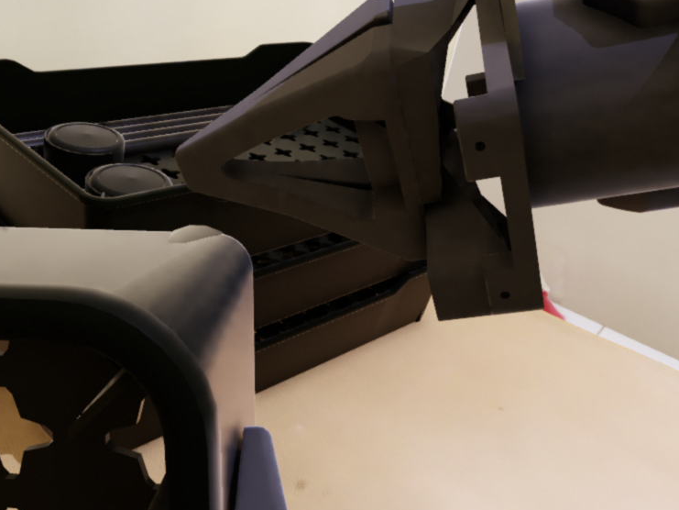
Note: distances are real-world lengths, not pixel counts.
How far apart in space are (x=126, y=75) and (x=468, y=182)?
1.225ft

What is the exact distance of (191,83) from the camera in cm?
59.8

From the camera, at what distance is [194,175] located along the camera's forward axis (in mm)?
247

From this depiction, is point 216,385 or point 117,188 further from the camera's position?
point 117,188

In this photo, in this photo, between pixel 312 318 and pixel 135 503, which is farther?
pixel 312 318

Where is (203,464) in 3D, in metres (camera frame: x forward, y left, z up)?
(0.069, 0.012, -0.018)

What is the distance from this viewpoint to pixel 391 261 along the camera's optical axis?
570 mm

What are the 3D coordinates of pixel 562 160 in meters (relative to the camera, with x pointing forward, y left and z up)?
(0.205, -0.056, 0.024)

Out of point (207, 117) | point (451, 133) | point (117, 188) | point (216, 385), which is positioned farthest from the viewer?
point (207, 117)

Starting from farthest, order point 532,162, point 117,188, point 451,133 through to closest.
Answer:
point 117,188, point 451,133, point 532,162

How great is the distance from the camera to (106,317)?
0.066 metres

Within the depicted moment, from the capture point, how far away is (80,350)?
125 mm

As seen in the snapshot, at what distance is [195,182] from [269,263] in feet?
1.007

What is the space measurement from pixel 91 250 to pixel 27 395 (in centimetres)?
3.8

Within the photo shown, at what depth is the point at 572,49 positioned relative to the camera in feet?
0.649

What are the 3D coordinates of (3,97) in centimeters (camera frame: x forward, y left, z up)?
(49.1, 21.0, 9.8)

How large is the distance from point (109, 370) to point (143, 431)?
0.347m

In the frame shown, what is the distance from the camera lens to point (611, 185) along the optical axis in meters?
0.212

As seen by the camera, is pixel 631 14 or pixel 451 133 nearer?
pixel 631 14

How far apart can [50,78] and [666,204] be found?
0.410 meters

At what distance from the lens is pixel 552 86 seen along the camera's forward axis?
0.198m

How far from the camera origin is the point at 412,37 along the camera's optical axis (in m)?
0.205

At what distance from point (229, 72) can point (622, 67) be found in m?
0.464
